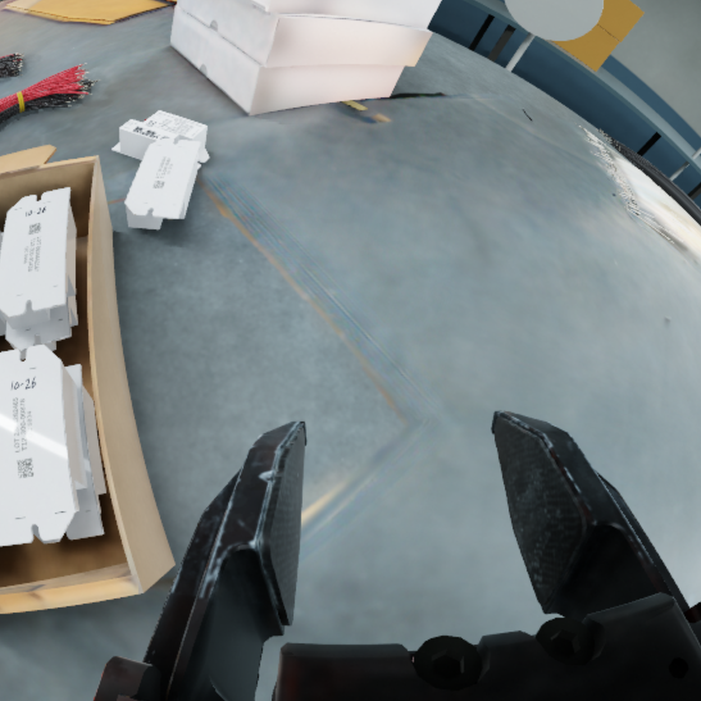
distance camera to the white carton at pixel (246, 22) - 0.289 meters
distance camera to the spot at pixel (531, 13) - 1.104 meters
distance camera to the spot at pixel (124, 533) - 0.120 meters
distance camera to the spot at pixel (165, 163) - 0.254 meters
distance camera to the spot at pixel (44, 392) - 0.138 meters
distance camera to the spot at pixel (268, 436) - 0.085 meters
